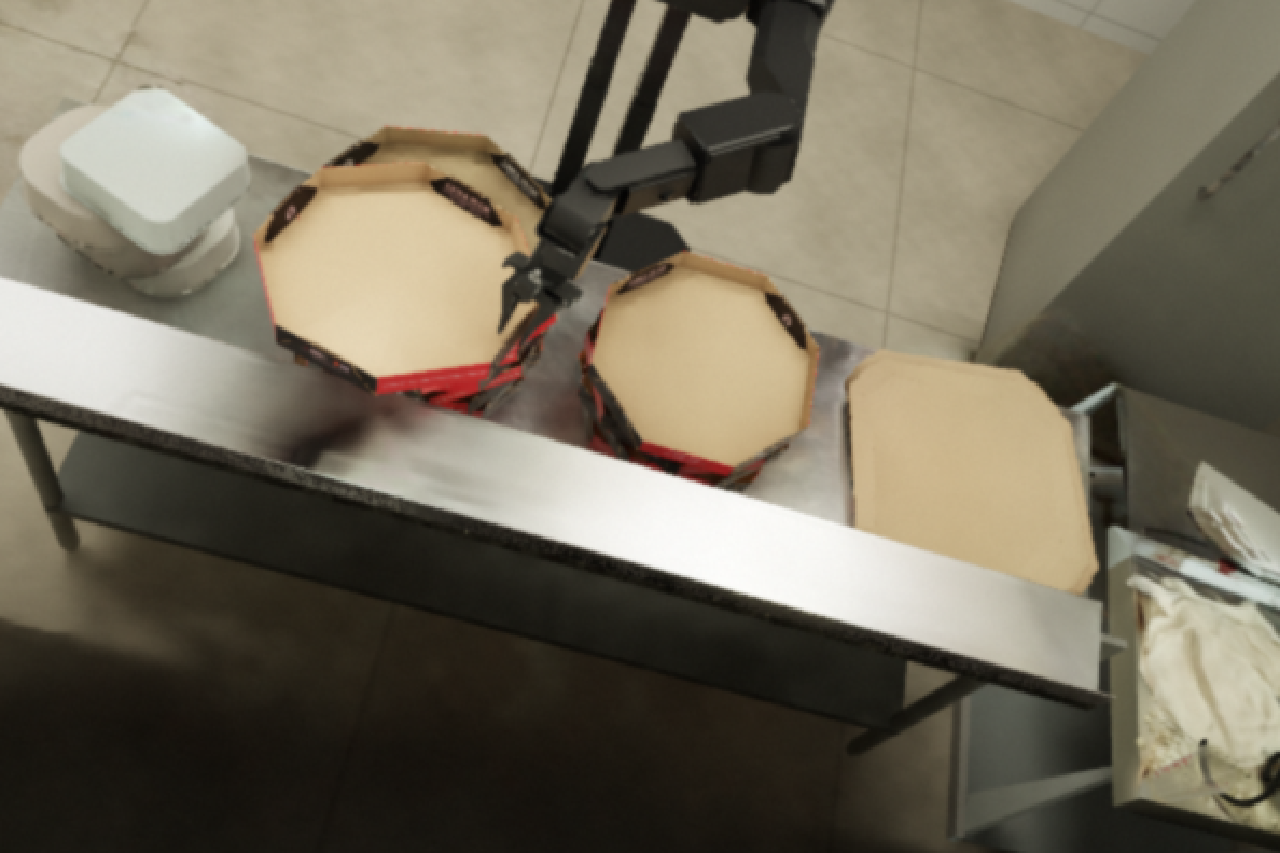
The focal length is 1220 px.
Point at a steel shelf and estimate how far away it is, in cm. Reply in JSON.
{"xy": [837, 589], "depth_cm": 182.2}
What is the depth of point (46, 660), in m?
2.430
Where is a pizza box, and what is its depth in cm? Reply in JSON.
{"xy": [666, 324], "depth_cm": 197.2}
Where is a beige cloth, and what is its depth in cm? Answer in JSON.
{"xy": [1205, 642], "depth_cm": 241.7}
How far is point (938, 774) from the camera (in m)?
2.885
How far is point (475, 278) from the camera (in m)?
1.688
